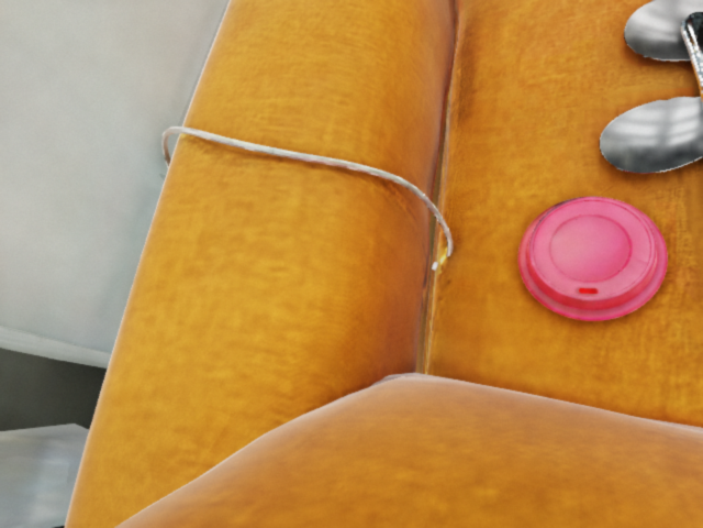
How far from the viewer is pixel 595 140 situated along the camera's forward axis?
34.9 cm

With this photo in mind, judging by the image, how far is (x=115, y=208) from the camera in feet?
1.228

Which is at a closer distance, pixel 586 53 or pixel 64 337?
pixel 64 337

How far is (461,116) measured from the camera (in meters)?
0.419

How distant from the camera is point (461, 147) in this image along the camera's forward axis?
405 millimetres

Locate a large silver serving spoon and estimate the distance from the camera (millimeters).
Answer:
(643, 133), 331 millimeters

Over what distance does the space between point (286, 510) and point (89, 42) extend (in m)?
0.395

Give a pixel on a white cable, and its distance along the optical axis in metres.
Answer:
[229, 141], 0.304 metres

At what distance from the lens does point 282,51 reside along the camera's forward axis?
0.343 meters

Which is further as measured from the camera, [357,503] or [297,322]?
[297,322]

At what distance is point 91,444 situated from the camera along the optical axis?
26.8 cm

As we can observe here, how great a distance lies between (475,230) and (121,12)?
368 mm

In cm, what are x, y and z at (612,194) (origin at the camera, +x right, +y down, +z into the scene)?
(20.3, -5.4, 32.9)

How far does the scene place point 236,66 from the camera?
349 mm

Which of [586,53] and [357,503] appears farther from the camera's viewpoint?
[586,53]

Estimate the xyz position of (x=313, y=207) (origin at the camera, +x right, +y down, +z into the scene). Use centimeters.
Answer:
(-2.6, -4.0, 29.6)

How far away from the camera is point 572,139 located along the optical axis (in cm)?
35.7

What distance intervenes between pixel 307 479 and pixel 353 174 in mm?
219

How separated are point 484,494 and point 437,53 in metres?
0.416
